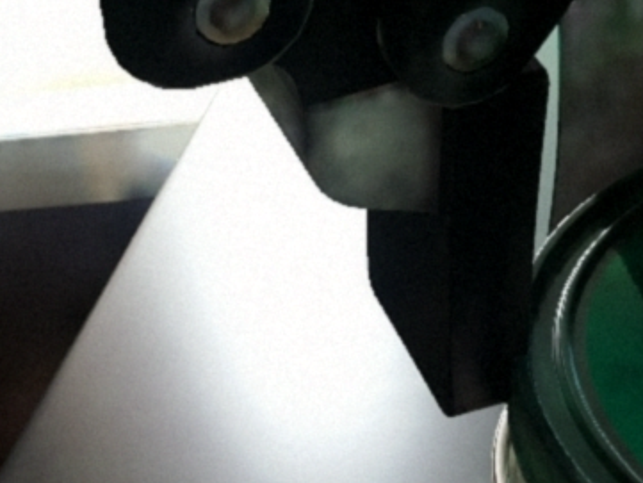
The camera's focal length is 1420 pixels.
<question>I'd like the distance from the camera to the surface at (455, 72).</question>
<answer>4.0 in</answer>
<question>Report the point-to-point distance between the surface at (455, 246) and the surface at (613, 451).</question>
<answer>0.8 in</answer>
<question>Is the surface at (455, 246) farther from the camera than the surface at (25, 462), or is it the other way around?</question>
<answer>the surface at (25, 462)</answer>
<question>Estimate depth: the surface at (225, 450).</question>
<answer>10.4 in</answer>
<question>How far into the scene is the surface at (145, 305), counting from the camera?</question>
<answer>12.8 in</answer>
